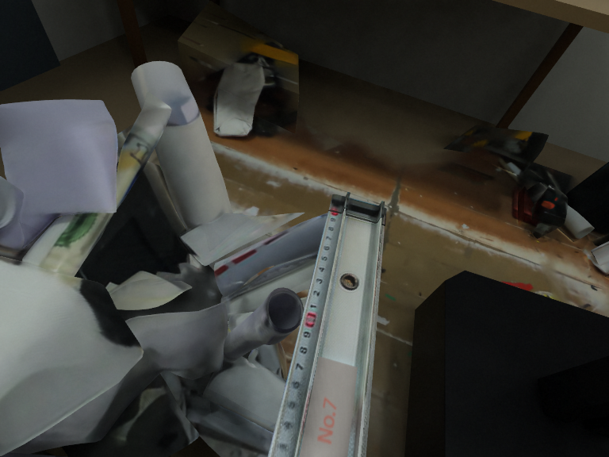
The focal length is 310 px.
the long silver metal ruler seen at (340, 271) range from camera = 23.2 centimeters
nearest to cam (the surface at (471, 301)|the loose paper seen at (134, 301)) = The loose paper seen at (134, 301)
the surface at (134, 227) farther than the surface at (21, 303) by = 36.1 centimeters
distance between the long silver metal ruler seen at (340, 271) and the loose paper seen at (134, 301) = 46.6 centimeters
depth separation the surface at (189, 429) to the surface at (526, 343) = 37.1 centimeters
